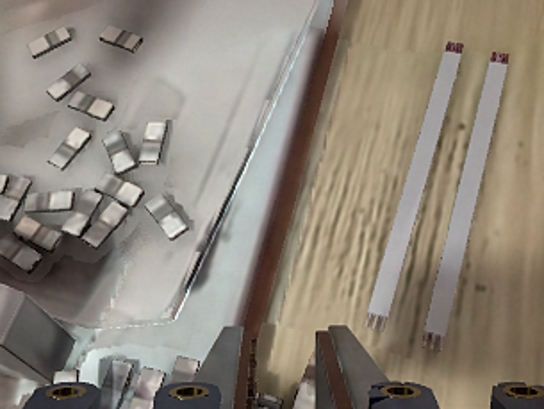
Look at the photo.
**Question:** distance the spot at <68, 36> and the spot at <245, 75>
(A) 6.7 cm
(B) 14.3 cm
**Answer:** A

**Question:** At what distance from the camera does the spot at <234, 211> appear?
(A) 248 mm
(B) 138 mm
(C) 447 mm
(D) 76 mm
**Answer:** A

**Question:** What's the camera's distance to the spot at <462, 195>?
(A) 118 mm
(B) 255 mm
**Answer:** B

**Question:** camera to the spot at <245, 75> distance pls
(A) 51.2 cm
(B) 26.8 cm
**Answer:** B

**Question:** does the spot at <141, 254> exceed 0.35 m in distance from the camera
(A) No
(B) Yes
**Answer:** A

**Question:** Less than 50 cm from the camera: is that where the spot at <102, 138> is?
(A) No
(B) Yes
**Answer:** B

